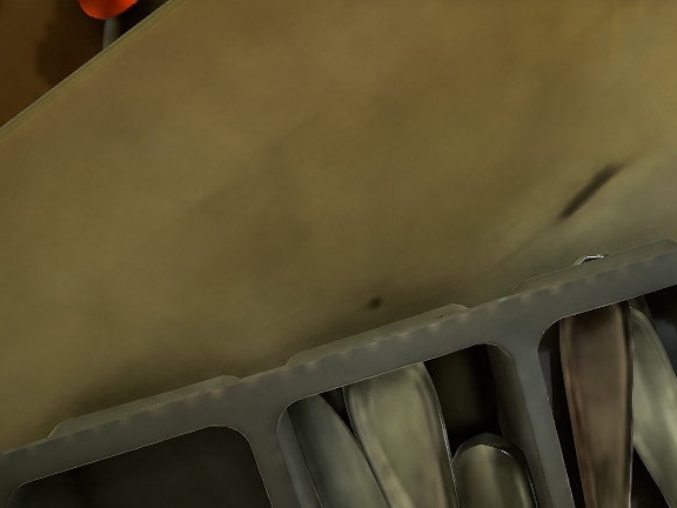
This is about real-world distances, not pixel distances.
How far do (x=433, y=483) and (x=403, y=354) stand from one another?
46 millimetres

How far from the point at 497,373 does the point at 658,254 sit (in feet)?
0.17

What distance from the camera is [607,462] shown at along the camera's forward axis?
10.15 inches

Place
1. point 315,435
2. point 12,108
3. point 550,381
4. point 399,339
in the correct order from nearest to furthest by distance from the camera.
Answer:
1. point 399,339
2. point 315,435
3. point 550,381
4. point 12,108

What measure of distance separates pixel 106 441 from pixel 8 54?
11.50 inches

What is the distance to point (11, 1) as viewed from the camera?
44.8 centimetres

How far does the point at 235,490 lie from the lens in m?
0.27

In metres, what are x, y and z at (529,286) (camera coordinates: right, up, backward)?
(0.051, -0.009, -0.251)

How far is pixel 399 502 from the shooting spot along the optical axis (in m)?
0.25

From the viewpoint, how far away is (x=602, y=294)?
0.720 ft

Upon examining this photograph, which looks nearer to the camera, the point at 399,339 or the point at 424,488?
the point at 399,339

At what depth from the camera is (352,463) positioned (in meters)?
0.25

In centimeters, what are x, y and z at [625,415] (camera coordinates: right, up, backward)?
(7.8, -4.4, -25.6)

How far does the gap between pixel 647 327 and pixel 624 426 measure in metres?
0.03

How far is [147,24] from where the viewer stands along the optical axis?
9.46 inches

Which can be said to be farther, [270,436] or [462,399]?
[462,399]

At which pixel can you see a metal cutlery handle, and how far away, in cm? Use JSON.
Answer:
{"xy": [659, 414], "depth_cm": 25.8}

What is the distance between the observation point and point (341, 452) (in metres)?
0.24
